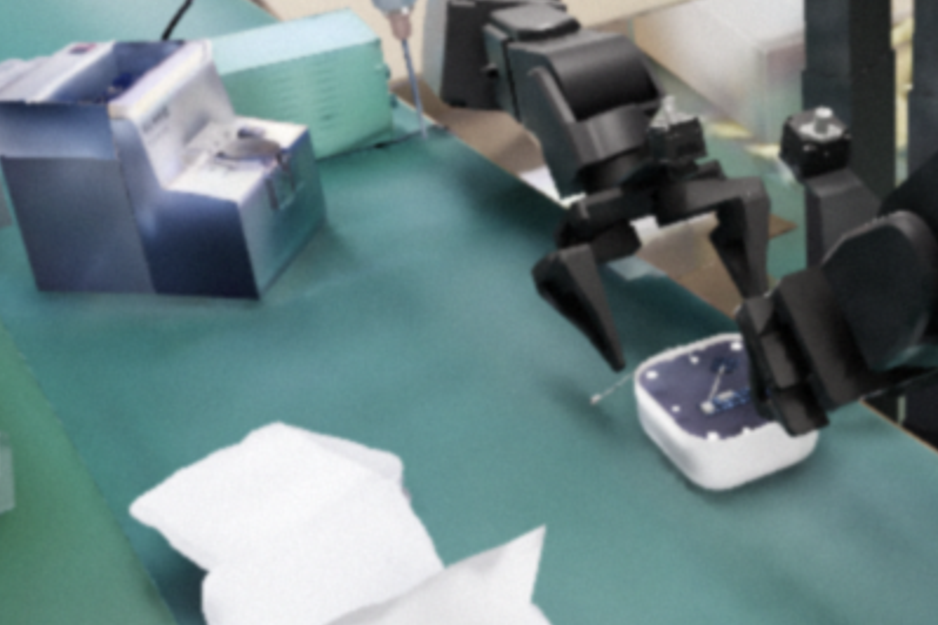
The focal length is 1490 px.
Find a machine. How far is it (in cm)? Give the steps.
Location: (245, 198)
Endpoints: (2, 170), (317, 170)
Apparent size = 317 − 2 = 315 px
Real size ≈ 22.9 cm
Depth = focal length × real size / apparent size = 1490 × 22.9 / 315 = 108.3 cm
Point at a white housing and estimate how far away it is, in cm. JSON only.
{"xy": [746, 457], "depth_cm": 85.7}
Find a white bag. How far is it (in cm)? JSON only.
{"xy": [276, 499], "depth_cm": 81.6}
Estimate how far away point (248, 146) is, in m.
1.130
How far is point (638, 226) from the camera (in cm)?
168.1
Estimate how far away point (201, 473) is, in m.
0.842
